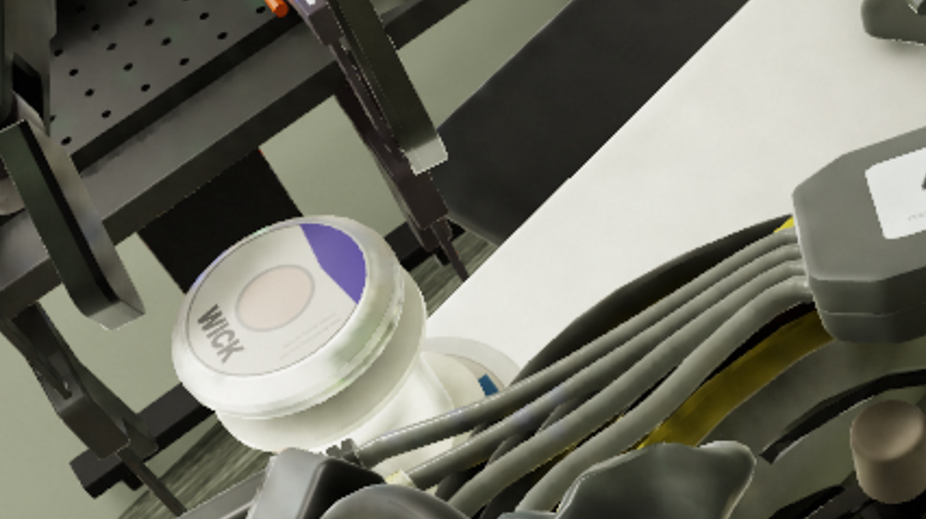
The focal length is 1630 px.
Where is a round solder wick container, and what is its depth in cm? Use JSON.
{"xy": [246, 313], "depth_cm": 29.1}
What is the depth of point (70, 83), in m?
0.909
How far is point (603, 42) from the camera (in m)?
1.757
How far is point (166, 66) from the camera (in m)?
0.894
